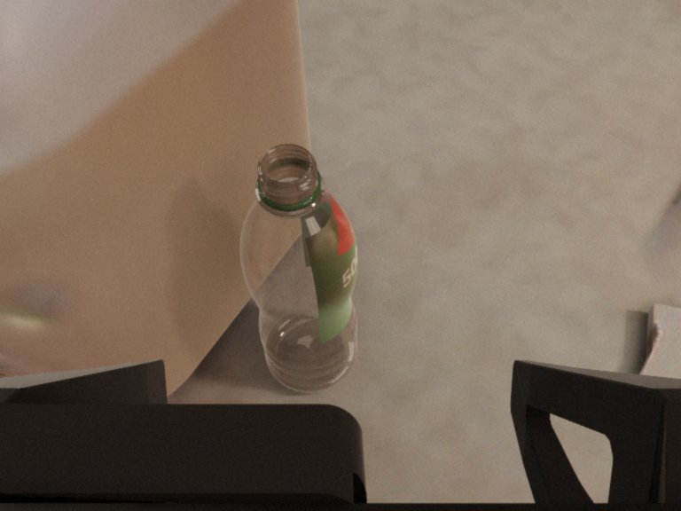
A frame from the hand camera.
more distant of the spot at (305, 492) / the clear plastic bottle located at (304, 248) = the clear plastic bottle located at (304, 248)
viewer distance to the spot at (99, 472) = 3.7 inches
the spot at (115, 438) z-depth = 3.9 inches
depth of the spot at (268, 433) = 3.8 inches
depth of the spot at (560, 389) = 5.8 inches
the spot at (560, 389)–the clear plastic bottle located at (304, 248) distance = 8.3 inches
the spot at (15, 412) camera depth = 4.0 inches
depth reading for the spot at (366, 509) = 3.3 inches
